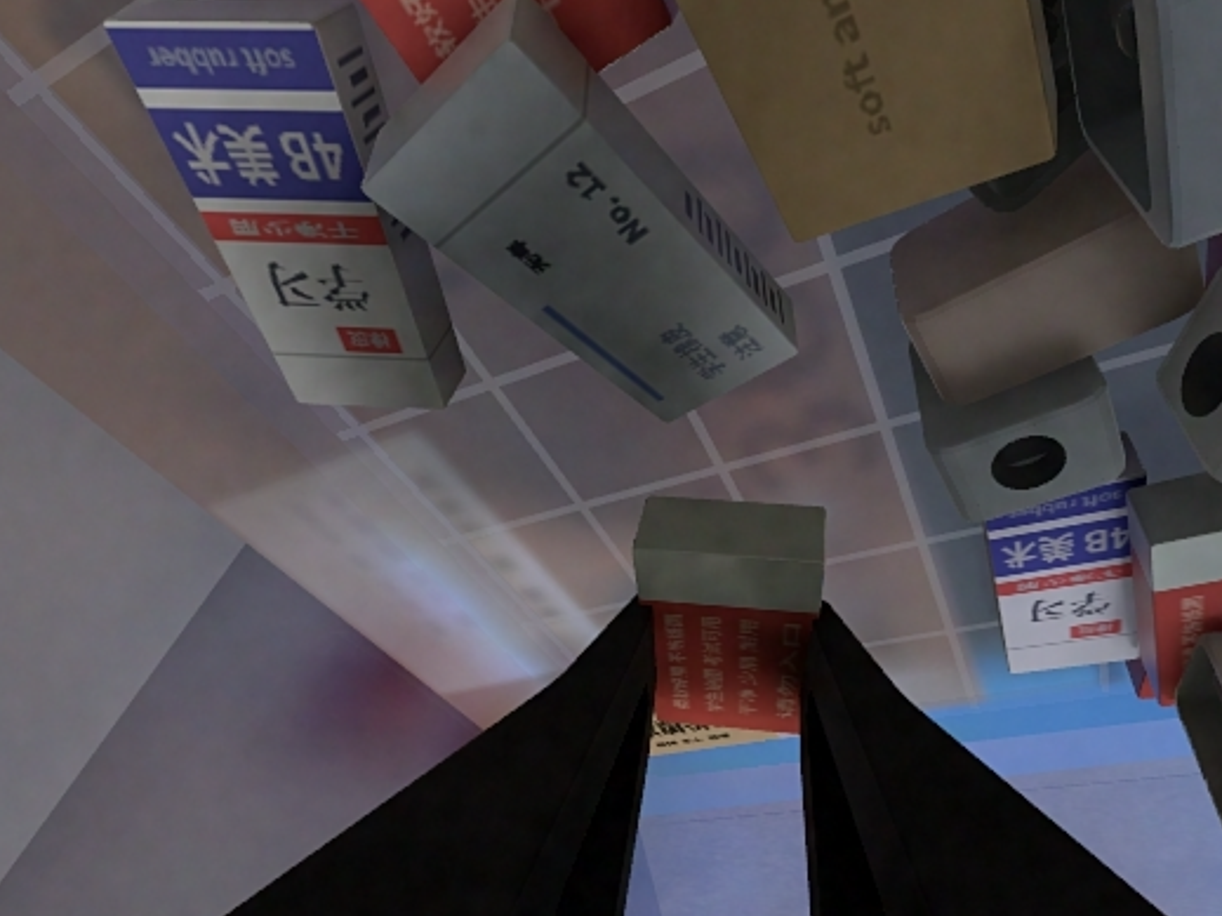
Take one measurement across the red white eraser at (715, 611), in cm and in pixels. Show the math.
Real size: about 2.4 cm
Edges: (652, 606), (812, 621)
Apparent size = sqrt((812 - 652)^2 + (621 - 606)^2) = 161 px
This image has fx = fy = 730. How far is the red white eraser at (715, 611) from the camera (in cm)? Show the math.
Depth = focal length * real size / apparent size = 730 * 2.4 / 161 = 10.9 cm
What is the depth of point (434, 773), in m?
0.065
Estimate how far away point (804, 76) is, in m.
0.063
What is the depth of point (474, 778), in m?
0.065
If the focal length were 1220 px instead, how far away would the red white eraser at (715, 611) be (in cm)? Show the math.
Depth = focal length * real size / apparent size = 1220 * 2.4 / 161 = 18.2 cm
